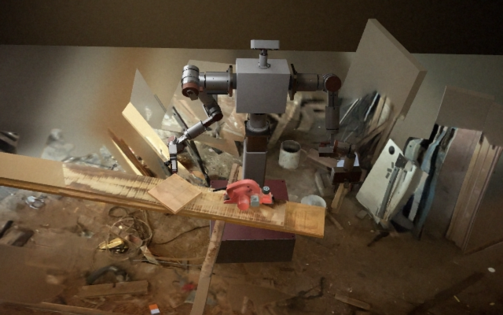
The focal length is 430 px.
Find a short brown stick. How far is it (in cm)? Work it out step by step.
Location: (354, 302)
Opposite edges: (334, 295), (367, 305)
Apparent size = √((367 − 334)² + (305 − 295)²) = 34 px
Physical size ≈ 22.8 cm
Depth = focal length × physical size / apparent size = 430 × 22.8 / 34 = 288.4 cm
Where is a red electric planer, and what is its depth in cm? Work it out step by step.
Location: (242, 195)
Opposite edges: (240, 180), (246, 209)
Apparent size = √((246 − 240)² + (209 − 180)²) = 30 px
Physical size ≈ 15.8 cm
Depth = focal length × physical size / apparent size = 430 × 15.8 / 30 = 226.5 cm
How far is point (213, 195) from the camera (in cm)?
240.2
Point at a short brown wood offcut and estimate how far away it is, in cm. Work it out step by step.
Location: (99, 291)
Opposite edges: (81, 291), (146, 286)
Apparent size = √((146 − 81)² + (291 − 286)²) = 65 px
Physical size ≈ 42.2 cm
Depth = focal length × physical size / apparent size = 430 × 42.2 / 65 = 279.2 cm
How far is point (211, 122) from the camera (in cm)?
272.5
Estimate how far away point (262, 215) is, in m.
2.314
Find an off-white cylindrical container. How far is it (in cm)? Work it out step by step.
Location: (288, 164)
Opposite edges: (287, 169), (291, 140)
Apparent size = √((291 − 287)² + (169 − 140)²) = 29 px
Physical size ≈ 27.1 cm
Depth = focal length × physical size / apparent size = 430 × 27.1 / 29 = 401.8 cm
